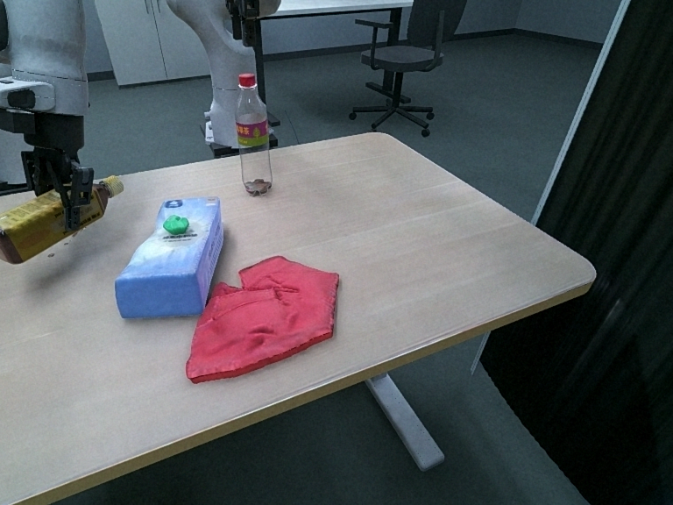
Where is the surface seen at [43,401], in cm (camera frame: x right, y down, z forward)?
(-34.4, 17.4, 43.7)

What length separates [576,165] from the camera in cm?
73.8

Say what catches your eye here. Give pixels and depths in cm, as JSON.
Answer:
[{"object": "red cloth", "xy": [246, 324], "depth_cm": 50.9}, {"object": "clear drink bottle", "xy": [251, 104], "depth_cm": 72.0}, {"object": "blue tissue pack", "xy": [178, 281], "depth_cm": 51.1}]

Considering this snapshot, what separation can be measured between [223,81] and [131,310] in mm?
617

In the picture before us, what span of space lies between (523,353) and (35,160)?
3.346 ft

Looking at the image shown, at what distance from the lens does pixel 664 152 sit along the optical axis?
0.595 meters

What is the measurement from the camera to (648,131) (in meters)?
0.611

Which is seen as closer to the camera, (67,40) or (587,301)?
(67,40)

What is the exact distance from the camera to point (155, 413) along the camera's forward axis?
0.435 meters

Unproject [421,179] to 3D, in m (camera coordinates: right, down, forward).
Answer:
(0.189, -0.167, 0.918)

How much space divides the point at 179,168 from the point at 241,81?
318 mm

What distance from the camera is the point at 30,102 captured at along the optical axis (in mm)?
474

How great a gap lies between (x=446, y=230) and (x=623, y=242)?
10.64 inches

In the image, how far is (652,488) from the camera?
0.721 m

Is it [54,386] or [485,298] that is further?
[485,298]

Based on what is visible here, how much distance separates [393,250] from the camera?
2.295 feet

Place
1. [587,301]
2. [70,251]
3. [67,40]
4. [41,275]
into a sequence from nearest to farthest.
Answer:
1. [67,40]
2. [41,275]
3. [70,251]
4. [587,301]

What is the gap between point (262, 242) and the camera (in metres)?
0.702
